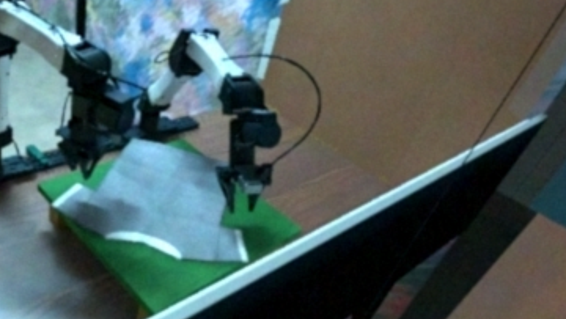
Operator: am i right that the surface at (62,167) is further from camera than the surface at (66,299)
Robot: yes
Operator: How far away from the viewer does the surface at (195,134) sit? No need to be exact.
Robot: 1.6 m
Operator: Give me the range from the camera to the surface at (310,35). No need to be exact.
Robot: 1.7 m
Operator: If I drew a straight line from the surface at (310,35) to the surface at (62,167), how long would it be? No need to be exact.
Robot: 0.9 m
Operator: Looking at this photo, what's the depth of the surface at (117,106)? No need to be exact.
Robot: 0.8 m
Operator: How far is the surface at (426,129) located from the surface at (117,106)? No need to be exact.
Robot: 1.0 m
